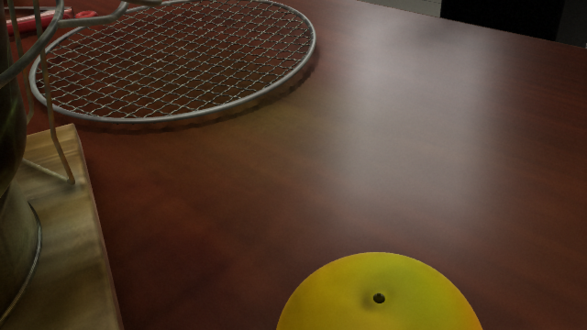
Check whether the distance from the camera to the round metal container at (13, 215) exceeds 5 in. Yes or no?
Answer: Yes.
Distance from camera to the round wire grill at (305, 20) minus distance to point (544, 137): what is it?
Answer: I'd say 6.2 in.
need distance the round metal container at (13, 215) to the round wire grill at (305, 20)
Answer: Straight line: 13.6 in.
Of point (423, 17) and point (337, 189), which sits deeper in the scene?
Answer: Farther: point (423, 17)
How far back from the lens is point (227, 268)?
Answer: About 10.3 in.
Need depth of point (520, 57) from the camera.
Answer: Depth: 17.0 in.
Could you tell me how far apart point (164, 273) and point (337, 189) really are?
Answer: roughly 4.4 in
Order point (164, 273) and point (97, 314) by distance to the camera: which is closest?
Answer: Point (97, 314), by the look of it.
